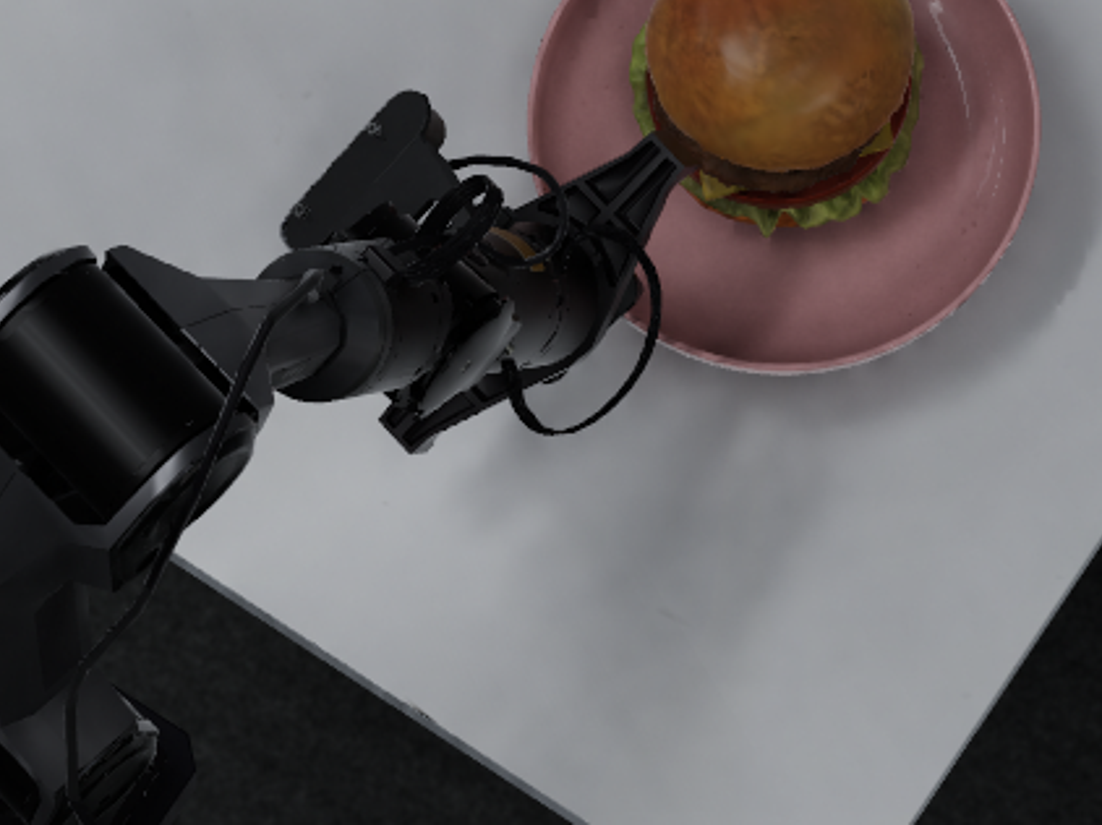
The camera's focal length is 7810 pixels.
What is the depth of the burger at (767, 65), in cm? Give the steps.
Physical size ≈ 12.1 cm
Edge pixels: (650, 9), (910, 134)
Size in the image = √((910 - 650)² + (134 - 9)²) = 288 px
Distance = focal length × physical size / size in the image = 7810 × 12.1 / 288 = 328.1 cm
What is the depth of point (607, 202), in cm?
306.9
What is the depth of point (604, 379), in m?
3.186
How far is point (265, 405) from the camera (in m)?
2.720
